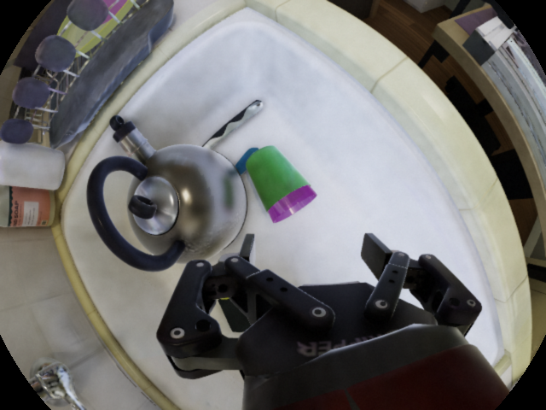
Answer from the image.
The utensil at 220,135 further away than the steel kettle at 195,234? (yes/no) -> yes
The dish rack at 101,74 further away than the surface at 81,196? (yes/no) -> no
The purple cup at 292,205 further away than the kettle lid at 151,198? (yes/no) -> yes
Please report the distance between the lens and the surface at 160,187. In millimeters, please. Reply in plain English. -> The z-distance from the camera to the surface at 160,187 is 223 mm.
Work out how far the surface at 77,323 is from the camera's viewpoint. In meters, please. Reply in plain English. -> In camera coordinates, the surface at 77,323 has a depth of 0.183 m.
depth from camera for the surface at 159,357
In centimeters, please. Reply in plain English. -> The surface at 159,357 is at a depth of 24.7 cm.
